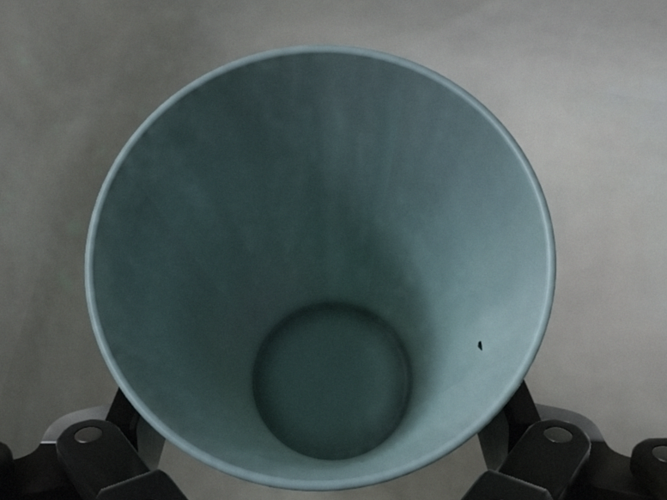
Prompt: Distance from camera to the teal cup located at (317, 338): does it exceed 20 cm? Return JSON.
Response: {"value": true}

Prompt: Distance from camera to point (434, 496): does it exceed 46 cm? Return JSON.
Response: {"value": false}

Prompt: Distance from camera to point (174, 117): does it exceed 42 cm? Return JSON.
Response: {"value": false}

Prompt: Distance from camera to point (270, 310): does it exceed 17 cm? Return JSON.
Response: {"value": true}

